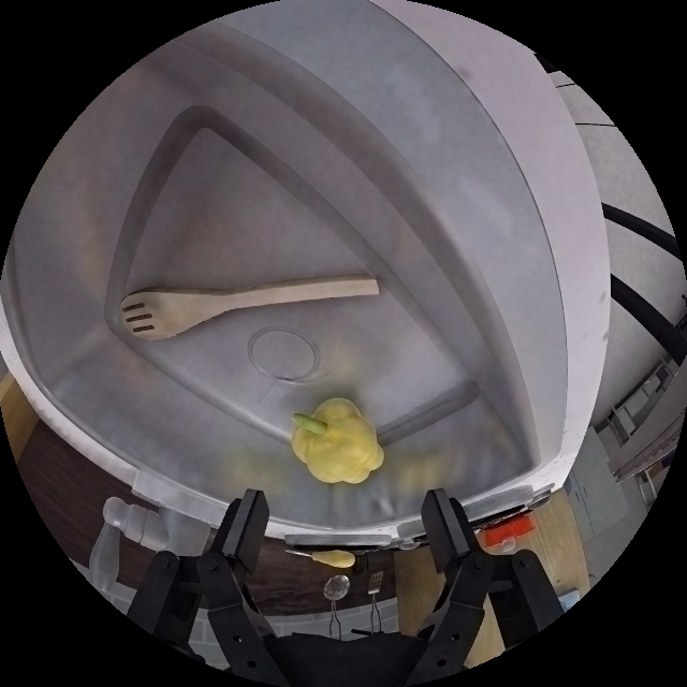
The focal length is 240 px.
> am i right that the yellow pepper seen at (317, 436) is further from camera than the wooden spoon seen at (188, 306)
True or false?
true
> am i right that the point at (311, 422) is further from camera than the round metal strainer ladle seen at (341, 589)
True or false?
false
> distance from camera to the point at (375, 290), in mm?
95
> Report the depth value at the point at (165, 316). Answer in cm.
10.2
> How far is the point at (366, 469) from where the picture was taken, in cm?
14.6
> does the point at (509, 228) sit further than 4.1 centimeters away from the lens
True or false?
false
